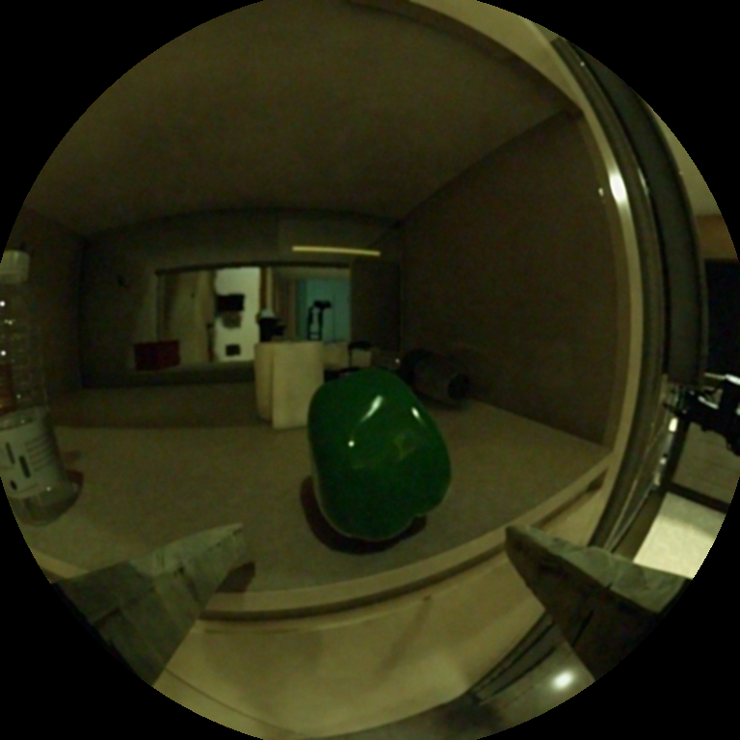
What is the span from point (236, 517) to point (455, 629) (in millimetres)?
209

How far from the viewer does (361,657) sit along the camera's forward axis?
11.4 cm

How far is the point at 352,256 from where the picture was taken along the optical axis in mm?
612

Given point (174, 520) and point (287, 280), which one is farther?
point (287, 280)

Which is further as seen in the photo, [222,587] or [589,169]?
[589,169]

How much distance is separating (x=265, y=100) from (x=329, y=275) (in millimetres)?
426

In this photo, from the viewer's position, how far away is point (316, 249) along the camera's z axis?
58.1 cm

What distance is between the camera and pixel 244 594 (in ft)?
0.264

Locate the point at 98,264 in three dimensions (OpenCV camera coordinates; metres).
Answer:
(-0.701, -0.273, 0.385)

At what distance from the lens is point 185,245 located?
473 mm

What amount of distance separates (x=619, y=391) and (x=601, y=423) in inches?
1.61

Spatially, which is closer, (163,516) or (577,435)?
(163,516)

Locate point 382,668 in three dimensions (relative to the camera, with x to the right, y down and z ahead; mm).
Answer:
(11, 267, 128)

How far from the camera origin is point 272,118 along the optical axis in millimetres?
231

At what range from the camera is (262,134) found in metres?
0.263

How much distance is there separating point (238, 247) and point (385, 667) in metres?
0.750

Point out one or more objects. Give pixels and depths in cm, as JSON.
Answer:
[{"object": "paper roll", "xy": [298, 378], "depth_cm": 30.7}, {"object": "beige cabinet door", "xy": [413, 648], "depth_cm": 13.2}, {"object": "green bell pepper", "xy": [361, 447], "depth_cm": 10.4}]

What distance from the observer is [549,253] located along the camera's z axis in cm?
25.7
